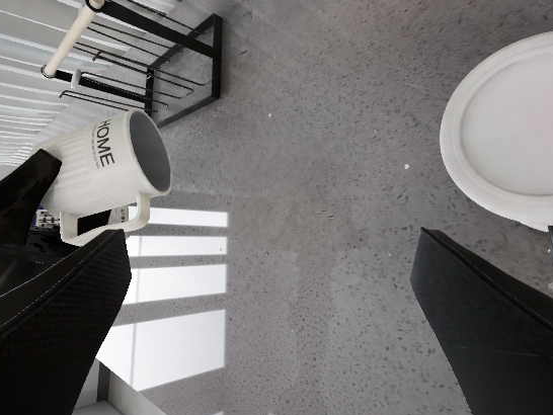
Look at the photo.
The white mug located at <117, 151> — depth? 10.8 inches
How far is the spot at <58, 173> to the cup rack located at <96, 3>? 8.3 inches
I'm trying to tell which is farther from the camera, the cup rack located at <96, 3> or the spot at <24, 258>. the cup rack located at <96, 3>
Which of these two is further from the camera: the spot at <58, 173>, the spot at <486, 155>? the spot at <58, 173>
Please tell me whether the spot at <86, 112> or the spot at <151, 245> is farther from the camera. the spot at <86, 112>
